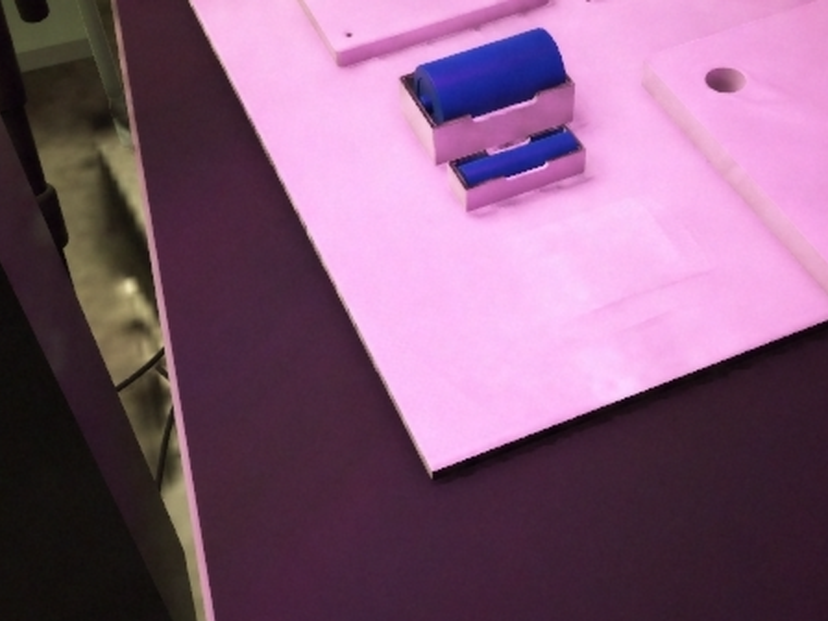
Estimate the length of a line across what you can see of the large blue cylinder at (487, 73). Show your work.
Real span ~ 2.9 cm
Edge pixels: (479, 46), (499, 108)
Apparent span = sqrt((499 - 479)**2 + (108 - 46)**2) = 65 px
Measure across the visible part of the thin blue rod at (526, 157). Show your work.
Real span ~ 5.1 cm
Edge pixels: (462, 179), (576, 141)
Apparent span = sqrt((576 - 462)**2 + (179 - 141)**2) = 120 px
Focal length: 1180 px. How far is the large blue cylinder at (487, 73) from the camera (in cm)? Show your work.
Depth = focal length * real span / apparent span = 1180 * 2.9 / 65 = 52.6 cm
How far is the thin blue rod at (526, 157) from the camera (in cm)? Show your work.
Depth = focal length * real span / apparent span = 1180 * 5.1 / 120 = 50.1 cm
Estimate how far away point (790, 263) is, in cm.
45.6
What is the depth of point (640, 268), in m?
0.46
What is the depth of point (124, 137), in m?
1.66
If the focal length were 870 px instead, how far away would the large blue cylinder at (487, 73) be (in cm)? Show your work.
Depth = focal length * real span / apparent span = 870 * 2.9 / 65 = 38.8 cm
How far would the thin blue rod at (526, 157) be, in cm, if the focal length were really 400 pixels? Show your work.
Depth = focal length * real span / apparent span = 400 * 5.1 / 120 = 17.0 cm
